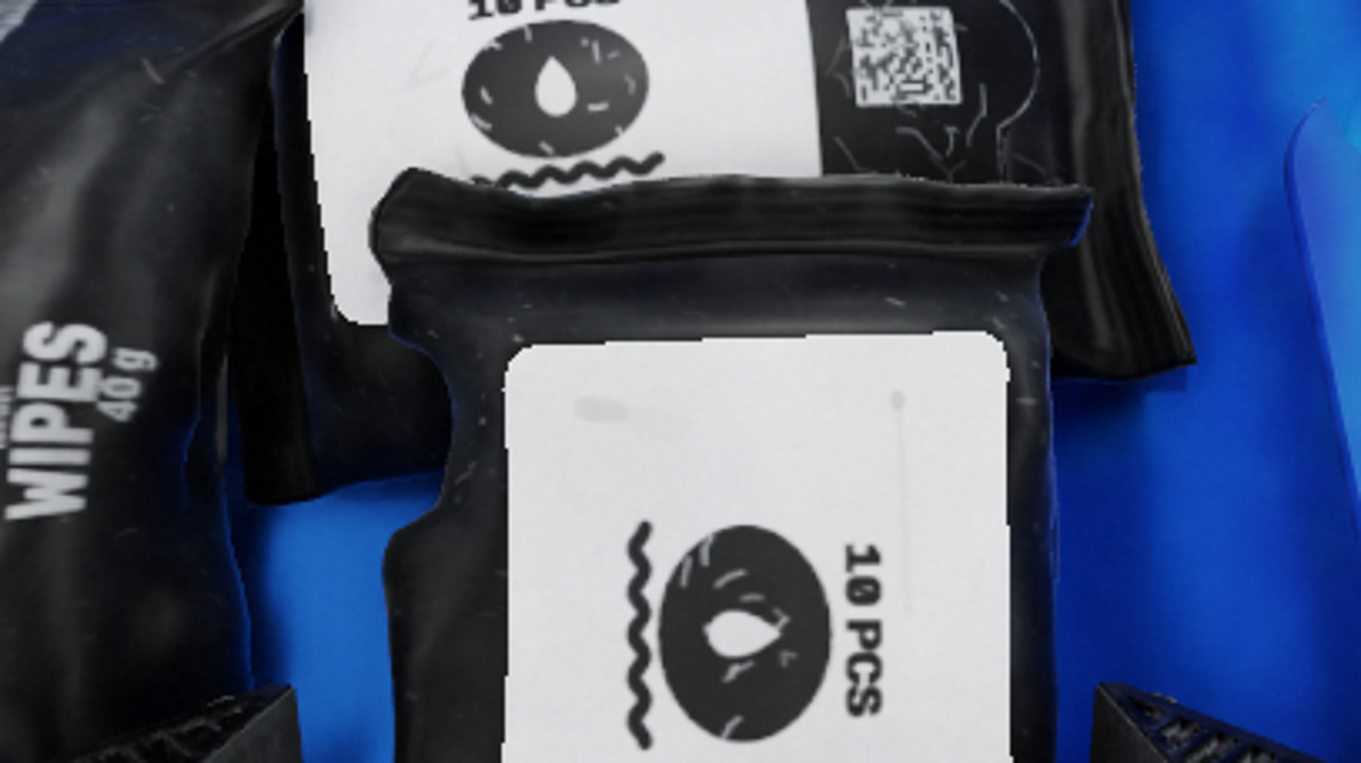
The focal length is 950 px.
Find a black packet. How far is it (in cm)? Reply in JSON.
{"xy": [790, 483], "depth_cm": 10.4}
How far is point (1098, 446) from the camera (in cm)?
13.7
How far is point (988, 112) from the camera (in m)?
0.13
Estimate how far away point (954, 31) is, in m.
0.13
